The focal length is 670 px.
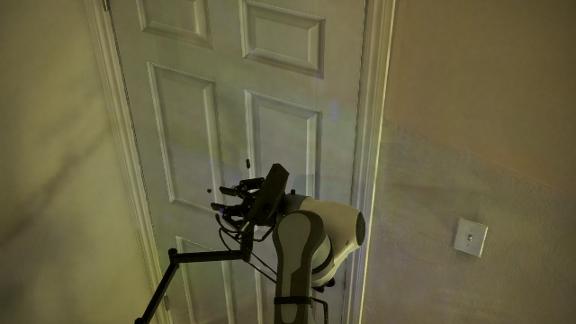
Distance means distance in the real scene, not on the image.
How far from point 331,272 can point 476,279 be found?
836 mm

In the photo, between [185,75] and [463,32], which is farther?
[185,75]

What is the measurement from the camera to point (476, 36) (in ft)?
5.010

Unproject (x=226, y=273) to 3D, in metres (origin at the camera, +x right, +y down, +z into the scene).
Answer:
(-0.240, 0.432, 2.594)

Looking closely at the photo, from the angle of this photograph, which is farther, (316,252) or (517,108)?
(517,108)

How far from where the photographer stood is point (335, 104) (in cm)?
183.5

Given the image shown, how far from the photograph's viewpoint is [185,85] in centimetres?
205.6

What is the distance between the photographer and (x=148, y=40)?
79.10 inches

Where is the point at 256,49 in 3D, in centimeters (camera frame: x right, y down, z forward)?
(-8.6, -31.0, 184.6)

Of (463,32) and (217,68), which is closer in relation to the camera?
(463,32)

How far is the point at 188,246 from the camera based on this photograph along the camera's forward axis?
259.4 cm

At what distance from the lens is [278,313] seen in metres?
1.180

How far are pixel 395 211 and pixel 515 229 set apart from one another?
34.3 centimetres

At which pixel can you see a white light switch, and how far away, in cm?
[471, 226], 187.3 cm

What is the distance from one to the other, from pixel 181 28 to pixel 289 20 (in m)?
0.360

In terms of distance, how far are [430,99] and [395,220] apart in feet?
1.516

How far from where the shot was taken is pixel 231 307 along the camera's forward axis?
2.734m

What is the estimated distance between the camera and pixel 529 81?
5.035ft
